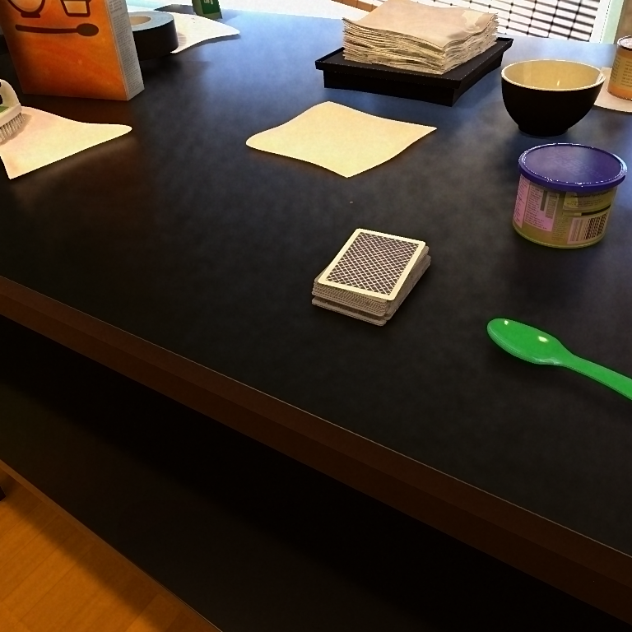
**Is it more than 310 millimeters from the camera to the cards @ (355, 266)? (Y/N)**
Y

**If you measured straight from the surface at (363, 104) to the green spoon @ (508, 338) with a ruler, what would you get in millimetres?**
519

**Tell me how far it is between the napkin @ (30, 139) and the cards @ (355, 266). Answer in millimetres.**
543

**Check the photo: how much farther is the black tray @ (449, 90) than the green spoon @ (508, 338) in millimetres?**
372

